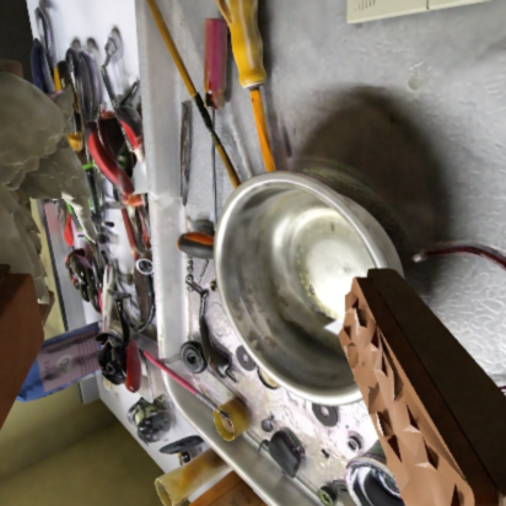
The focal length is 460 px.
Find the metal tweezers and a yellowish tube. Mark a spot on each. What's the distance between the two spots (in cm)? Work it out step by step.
Metal tweezers: pixel (187, 135), depth ≈ 37.5 cm
Yellowish tube: pixel (173, 496), depth ≈ 43.5 cm
Difference across the image ≈ 32.7 cm
Depth difference = 43.5 - 37.5 = 6.0 cm
Straight-line distance = √(difference across the image² + depth difference²) = √(32.7² + 6.0²) = 33.2 cm
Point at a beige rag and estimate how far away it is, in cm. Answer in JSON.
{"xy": [9, 119], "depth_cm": 8.8}
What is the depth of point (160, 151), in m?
0.390
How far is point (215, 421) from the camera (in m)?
0.440
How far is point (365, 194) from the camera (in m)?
0.263
